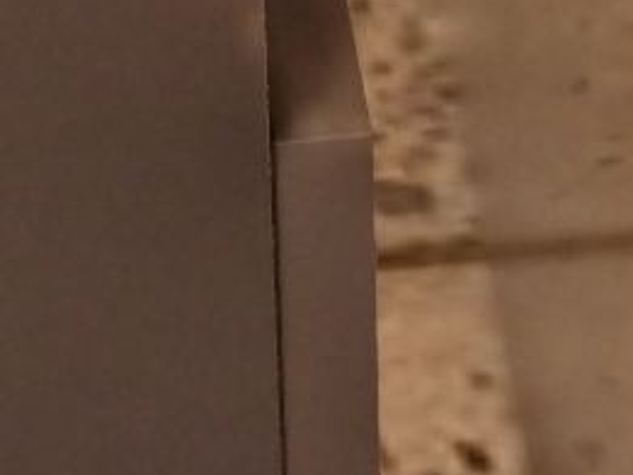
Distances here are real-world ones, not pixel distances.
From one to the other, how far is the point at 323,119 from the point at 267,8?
0.035 m

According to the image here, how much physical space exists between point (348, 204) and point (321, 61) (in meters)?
0.028

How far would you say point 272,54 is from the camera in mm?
1198

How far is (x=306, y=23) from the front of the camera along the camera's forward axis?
1.205m

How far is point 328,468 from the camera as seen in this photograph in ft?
4.053

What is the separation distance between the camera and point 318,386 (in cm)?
122.1

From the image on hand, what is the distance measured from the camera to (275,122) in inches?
46.58

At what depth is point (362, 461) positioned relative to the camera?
4.052ft

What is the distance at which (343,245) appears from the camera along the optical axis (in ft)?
3.929

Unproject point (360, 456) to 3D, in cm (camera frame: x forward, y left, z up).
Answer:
(123.4, -0.9, -4.3)

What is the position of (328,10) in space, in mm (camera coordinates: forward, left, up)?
(1208, -2, 44)

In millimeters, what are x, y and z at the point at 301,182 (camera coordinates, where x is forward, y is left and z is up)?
(1186, 3, 10)

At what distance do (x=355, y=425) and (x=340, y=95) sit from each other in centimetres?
7.5

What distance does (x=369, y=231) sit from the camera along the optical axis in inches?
47.10

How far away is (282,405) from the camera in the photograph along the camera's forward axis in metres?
1.224

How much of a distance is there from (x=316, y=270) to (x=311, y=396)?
33mm

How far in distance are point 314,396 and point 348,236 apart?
4.1 cm
